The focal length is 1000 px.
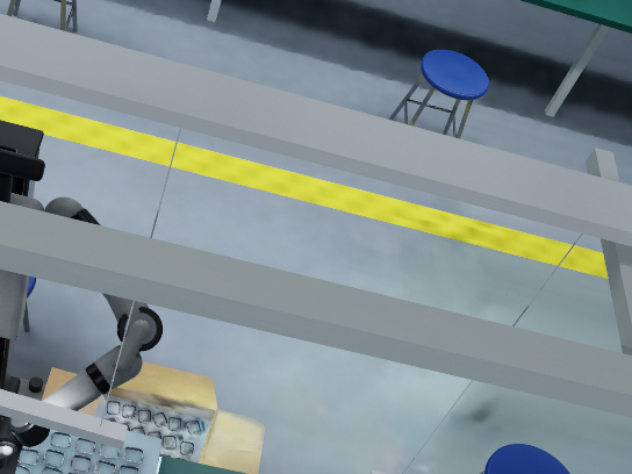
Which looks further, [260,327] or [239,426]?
[239,426]

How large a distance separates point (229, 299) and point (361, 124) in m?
0.398

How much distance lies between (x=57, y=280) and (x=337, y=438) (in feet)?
7.794

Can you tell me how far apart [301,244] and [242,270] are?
9.141ft

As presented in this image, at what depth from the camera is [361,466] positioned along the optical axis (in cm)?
327.7

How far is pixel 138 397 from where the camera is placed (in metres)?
2.843

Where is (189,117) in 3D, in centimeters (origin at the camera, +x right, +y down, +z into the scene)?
(-16.0, -15.0, 127.3)

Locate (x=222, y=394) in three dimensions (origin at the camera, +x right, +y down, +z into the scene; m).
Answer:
(-0.312, 0.524, 3.300)

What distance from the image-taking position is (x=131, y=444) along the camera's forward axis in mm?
2265

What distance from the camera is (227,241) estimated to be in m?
3.779

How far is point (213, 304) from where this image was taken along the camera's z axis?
3.526 ft

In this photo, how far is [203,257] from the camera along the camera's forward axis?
3.596ft

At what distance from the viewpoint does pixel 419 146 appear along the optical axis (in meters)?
1.370

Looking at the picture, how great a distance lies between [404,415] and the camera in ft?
11.406

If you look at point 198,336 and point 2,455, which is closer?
point 2,455

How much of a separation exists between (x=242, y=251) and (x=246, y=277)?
8.786 ft

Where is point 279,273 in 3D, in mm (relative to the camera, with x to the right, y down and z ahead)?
(-41, 41, 1114)

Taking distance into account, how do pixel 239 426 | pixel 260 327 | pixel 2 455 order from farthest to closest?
pixel 239 426 > pixel 2 455 > pixel 260 327

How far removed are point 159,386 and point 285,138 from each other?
5.661ft

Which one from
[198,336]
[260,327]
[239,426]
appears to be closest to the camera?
[260,327]

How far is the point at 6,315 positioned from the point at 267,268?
4.136 feet

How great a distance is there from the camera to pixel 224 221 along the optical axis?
12.615 ft
